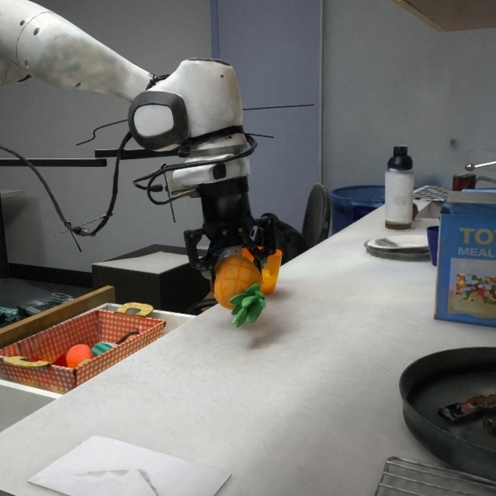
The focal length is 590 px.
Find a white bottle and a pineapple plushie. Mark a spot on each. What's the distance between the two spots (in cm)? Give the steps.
White bottle: at (401, 181), depth ≈ 161.3 cm
Pineapple plushie: at (244, 293), depth ≈ 88.0 cm
Gap in the image plane ≈ 50.3 cm
Depth gap = 161.3 - 88.0 = 73.3 cm
Total distance = √(gap in the image plane² + depth gap²) = √(50.3² + 73.3²) = 88.9 cm
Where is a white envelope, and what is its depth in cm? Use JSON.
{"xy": [145, 487], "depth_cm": 51.8}
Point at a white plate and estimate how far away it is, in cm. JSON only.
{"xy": [407, 242], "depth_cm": 143.1}
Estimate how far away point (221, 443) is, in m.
0.596
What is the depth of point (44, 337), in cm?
110.3
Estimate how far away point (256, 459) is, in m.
0.566
